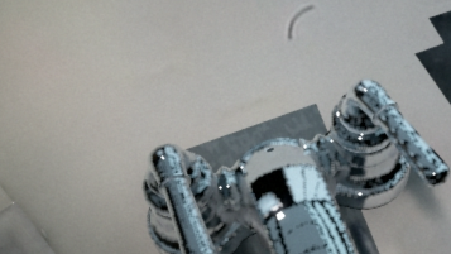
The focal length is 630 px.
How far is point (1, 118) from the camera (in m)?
0.418
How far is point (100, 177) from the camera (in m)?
0.388
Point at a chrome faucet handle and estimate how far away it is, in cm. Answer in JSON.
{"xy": [183, 185], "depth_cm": 28.2}
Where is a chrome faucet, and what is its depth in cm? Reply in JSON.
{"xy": [286, 207], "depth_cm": 29.8}
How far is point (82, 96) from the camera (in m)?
0.424
